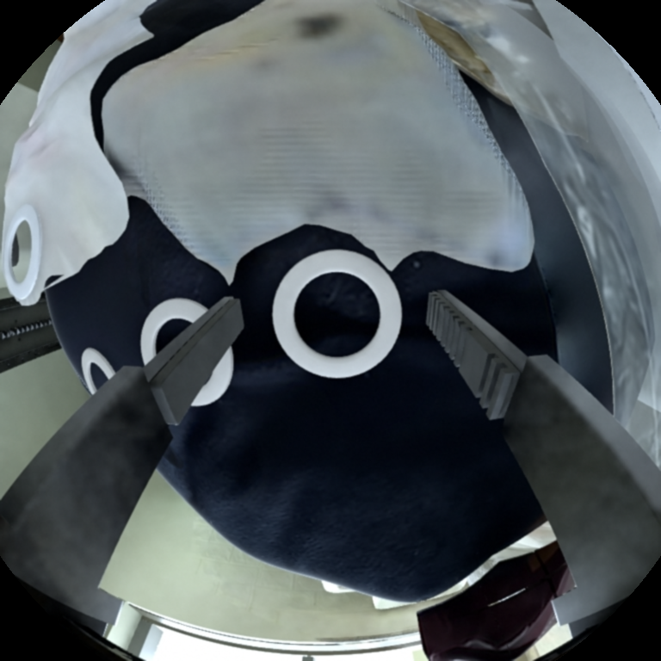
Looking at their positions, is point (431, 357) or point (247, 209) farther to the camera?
point (431, 357)

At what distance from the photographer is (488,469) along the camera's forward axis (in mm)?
127

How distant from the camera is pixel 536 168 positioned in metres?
0.097

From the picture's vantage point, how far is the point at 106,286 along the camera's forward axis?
0.123 metres

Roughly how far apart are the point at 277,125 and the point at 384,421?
13.4 centimetres

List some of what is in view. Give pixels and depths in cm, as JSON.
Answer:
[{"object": "white cloth", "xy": [81, 182], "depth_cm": 7.9}, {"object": "white ring", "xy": [26, 288], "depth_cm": 8.6}]

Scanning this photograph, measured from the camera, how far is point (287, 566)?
148 mm

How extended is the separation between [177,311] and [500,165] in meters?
0.154

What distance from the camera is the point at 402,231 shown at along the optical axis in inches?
3.93

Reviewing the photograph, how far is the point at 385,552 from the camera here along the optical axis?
0.124m

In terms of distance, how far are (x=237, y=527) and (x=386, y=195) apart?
0.682ft

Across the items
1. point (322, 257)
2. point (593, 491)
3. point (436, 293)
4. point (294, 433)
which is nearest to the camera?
point (593, 491)

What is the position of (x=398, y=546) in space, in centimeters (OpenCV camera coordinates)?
(4.0, 12.6, 12.4)

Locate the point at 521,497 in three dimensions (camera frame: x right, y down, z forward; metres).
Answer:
(0.122, 0.107, 0.124)

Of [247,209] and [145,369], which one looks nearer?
[145,369]

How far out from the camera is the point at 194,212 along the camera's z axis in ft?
0.290

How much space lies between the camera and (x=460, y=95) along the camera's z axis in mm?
76

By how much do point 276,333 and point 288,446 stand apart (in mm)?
62
